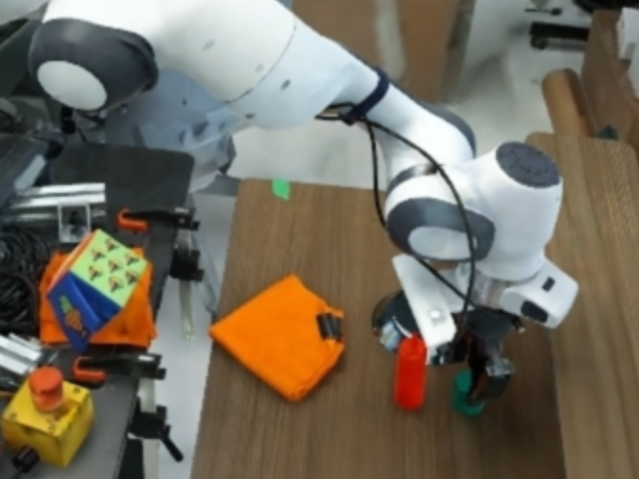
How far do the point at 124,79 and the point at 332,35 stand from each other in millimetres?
1864

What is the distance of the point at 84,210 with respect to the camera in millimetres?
1606

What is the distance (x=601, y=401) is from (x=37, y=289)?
2.212 feet

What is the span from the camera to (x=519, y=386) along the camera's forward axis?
5.051 feet

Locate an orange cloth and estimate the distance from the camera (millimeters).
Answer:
[311, 334], 1549 millimeters

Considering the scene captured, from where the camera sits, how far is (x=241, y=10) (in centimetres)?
111.0

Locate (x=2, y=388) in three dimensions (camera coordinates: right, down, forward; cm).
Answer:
(-37.2, 17.5, 143.1)

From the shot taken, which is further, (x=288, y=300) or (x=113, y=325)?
(x=288, y=300)

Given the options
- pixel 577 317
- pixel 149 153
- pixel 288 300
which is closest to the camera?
pixel 577 317

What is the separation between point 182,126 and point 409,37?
3.324 feet

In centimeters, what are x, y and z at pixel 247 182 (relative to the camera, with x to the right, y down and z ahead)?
(-10.6, -8.4, 178.8)

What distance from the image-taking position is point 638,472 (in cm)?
129.4

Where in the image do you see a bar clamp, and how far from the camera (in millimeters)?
[149,363], 1416 millimeters

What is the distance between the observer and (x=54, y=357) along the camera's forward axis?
4.773 feet

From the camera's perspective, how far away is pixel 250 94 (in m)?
1.14

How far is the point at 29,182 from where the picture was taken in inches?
62.55

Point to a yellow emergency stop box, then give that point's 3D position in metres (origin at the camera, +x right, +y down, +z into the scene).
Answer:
(63,424), at (-0.279, 0.202, 1.330)

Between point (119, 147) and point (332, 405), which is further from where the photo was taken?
point (119, 147)

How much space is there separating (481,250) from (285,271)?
1.458ft

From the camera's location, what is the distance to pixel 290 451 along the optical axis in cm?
143.8

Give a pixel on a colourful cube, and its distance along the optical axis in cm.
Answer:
(90, 277), 141.8 cm
